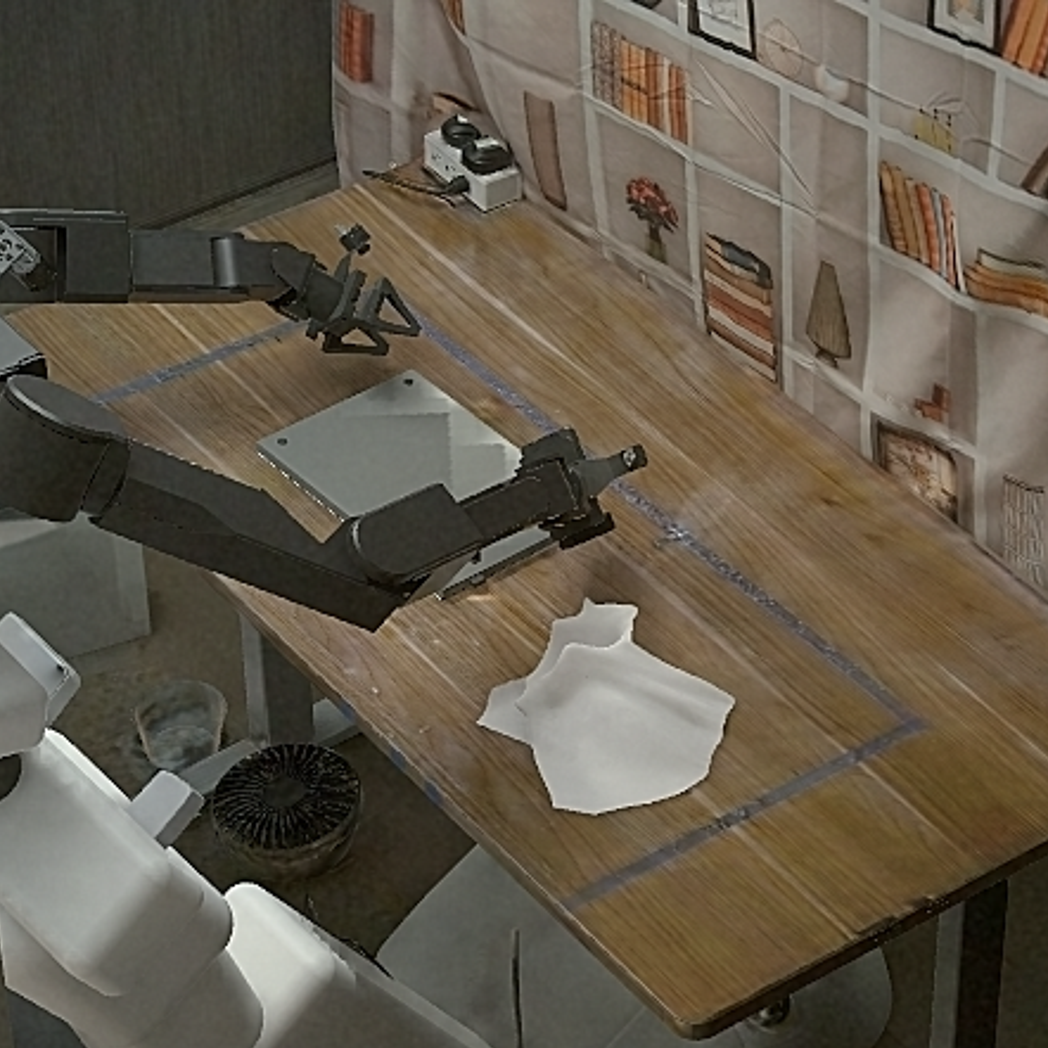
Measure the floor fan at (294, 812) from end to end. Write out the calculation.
Physical span: about 21.2 cm
Edges: (209, 812), (362, 812)
Apparent span = 362 - 209 = 153 px
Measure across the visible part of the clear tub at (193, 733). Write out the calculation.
Physical span: about 12.9 cm
Edges: (142, 738), (225, 703)
Apparent span = sqrt((225 - 142)^2 + (738 - 703)^2) = 90 px
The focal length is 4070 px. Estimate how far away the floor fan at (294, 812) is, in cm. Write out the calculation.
Distance from the camera = focal length * physical span / apparent span = 4070 * 21.2 / 153 = 563.9 cm
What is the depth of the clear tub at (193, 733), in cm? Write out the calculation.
Distance from the camera = focal length * physical span / apparent span = 4070 * 12.9 / 90 = 583.4 cm
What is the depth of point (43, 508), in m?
4.047
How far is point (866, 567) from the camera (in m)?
4.694
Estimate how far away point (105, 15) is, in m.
6.374
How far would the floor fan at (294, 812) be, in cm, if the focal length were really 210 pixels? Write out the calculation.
Distance from the camera = focal length * physical span / apparent span = 210 * 21.2 / 153 = 29.1 cm
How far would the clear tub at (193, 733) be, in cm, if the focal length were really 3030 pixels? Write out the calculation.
Distance from the camera = focal length * physical span / apparent span = 3030 * 12.9 / 90 = 434.3 cm
